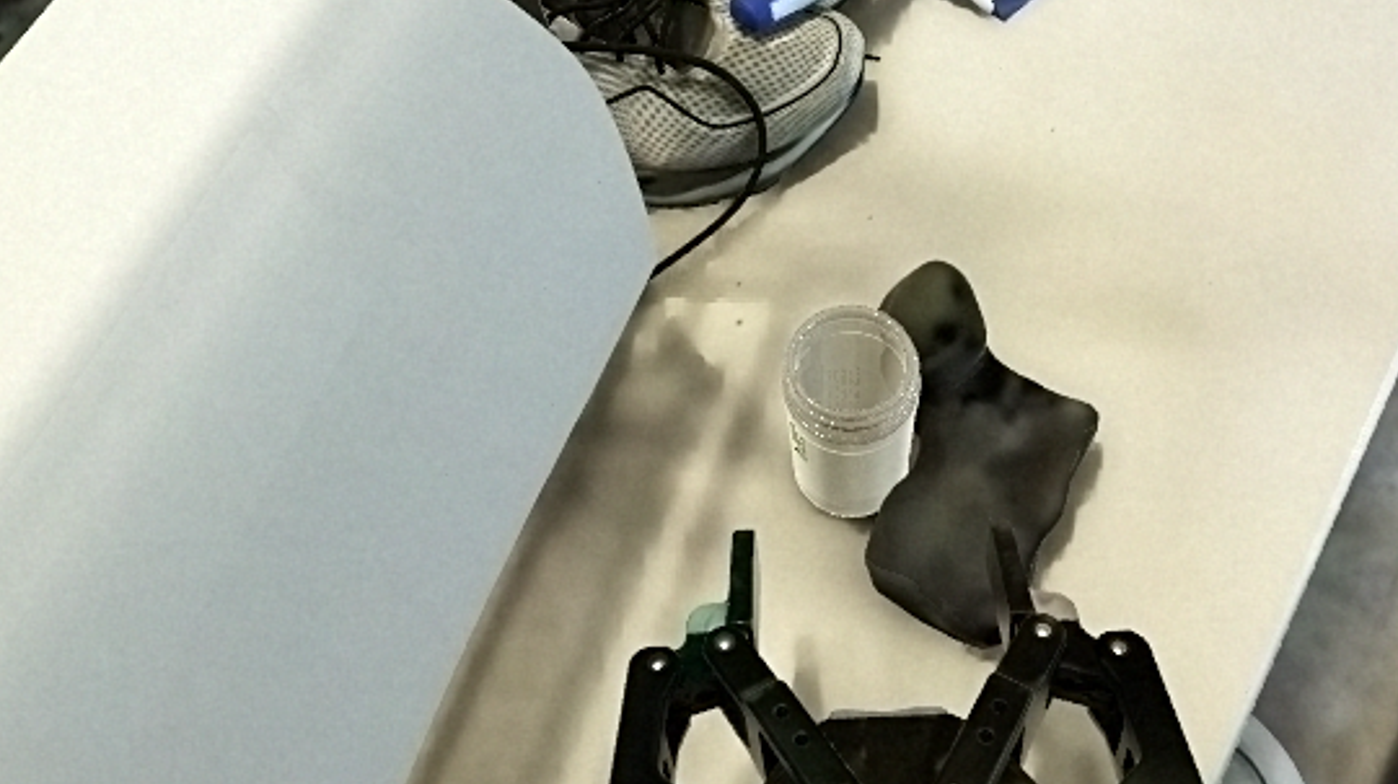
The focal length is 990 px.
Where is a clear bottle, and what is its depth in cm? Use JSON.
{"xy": [845, 428], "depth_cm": 32.6}
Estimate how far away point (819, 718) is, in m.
0.372
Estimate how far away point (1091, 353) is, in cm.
43.0
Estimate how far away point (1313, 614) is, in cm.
118.7
